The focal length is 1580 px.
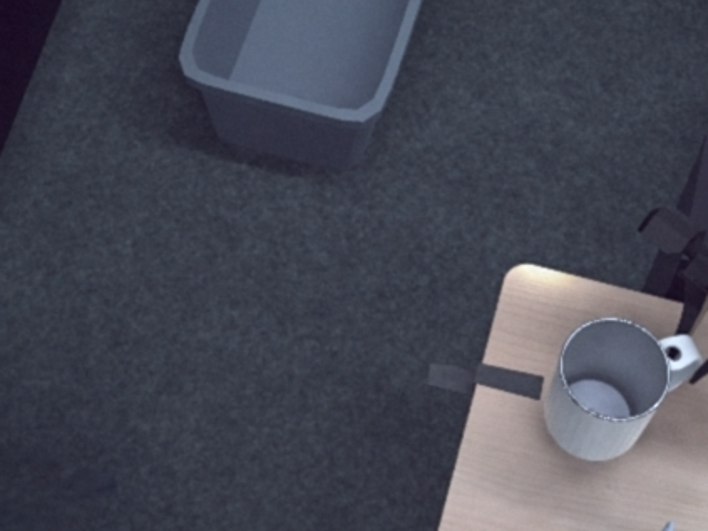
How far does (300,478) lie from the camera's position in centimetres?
197.9

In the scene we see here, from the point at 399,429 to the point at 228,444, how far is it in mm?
216

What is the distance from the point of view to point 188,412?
2016 mm

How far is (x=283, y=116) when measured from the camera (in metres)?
2.079

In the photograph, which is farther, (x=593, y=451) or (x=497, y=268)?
(x=497, y=268)

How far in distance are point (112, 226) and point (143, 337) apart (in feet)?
0.561

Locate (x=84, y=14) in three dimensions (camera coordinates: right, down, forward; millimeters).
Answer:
(-390, -363, 2301)

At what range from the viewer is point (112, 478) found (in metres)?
1.973

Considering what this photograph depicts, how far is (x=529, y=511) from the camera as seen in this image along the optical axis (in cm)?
126.9

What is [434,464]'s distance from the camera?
1.991m

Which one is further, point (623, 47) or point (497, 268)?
point (623, 47)

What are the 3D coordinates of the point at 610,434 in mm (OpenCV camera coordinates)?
(194, 128, 1197)

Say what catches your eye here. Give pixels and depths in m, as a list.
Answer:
- white mug (603, 360): 1.267 m

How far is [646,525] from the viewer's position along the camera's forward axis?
126.6 centimetres

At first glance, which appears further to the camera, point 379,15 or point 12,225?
point 379,15

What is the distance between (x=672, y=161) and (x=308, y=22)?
0.559 meters

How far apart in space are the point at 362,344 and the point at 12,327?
0.453m

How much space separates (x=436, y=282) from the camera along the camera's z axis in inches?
83.16
